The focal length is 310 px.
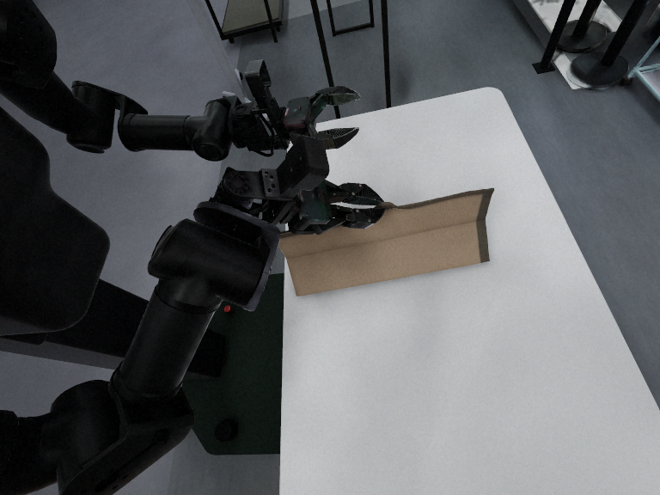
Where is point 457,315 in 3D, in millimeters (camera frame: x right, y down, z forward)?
(239, 128, 590)

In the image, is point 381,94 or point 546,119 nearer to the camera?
point 546,119

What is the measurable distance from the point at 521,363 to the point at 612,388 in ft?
0.414

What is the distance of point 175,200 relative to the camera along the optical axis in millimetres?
2037

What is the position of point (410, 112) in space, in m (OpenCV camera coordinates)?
(0.221, -0.372, 0.865)

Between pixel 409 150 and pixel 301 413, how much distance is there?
2.120 feet

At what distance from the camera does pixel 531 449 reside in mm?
478

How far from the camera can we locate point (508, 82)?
1.939 metres

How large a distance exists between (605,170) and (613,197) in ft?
0.525

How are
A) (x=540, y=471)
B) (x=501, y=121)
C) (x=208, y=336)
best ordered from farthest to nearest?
(x=208, y=336) → (x=501, y=121) → (x=540, y=471)

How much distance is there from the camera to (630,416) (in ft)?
1.547

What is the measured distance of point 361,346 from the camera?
60.1 centimetres

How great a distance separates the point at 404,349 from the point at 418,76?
2.112 meters

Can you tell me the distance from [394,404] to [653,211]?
162.6 cm

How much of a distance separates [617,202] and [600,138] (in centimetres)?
40.1

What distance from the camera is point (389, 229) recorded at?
0.597m

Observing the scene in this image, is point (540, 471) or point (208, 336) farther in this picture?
point (208, 336)

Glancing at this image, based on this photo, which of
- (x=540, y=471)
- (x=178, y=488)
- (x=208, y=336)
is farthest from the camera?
(x=178, y=488)

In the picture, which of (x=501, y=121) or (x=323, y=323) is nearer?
(x=323, y=323)

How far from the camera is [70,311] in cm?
44.6

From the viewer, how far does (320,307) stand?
65.6 cm

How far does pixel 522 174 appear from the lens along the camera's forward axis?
0.700 m

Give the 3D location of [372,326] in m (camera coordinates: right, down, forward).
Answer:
(0.083, 0.154, 0.615)
